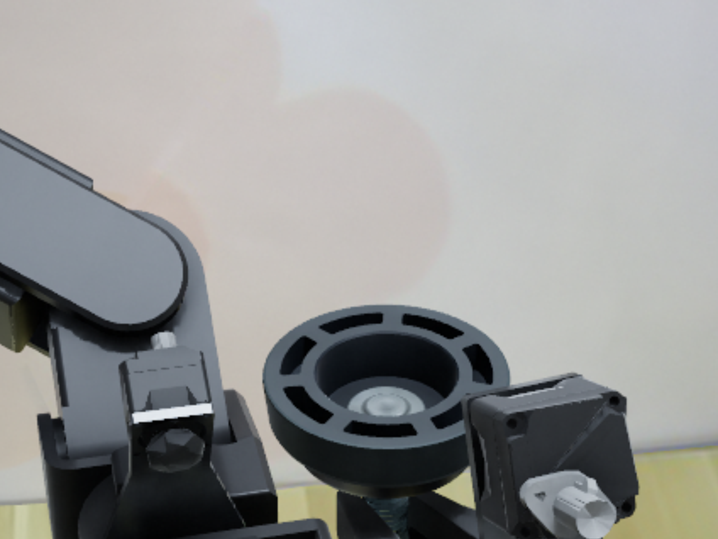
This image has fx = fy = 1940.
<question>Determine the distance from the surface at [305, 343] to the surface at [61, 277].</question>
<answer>~23.0 centimetres</answer>
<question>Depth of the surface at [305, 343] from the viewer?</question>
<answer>~47.9 centimetres</answer>
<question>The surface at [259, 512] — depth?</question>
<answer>~66.0 centimetres</answer>
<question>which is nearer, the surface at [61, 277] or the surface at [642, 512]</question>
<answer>The surface at [61, 277]</answer>
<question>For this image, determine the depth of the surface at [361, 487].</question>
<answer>~45.6 centimetres</answer>
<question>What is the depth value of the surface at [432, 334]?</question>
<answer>~47.8 centimetres</answer>
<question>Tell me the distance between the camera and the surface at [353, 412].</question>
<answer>~45.1 centimetres</answer>
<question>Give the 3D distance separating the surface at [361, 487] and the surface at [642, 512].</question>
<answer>~64.3 centimetres</answer>
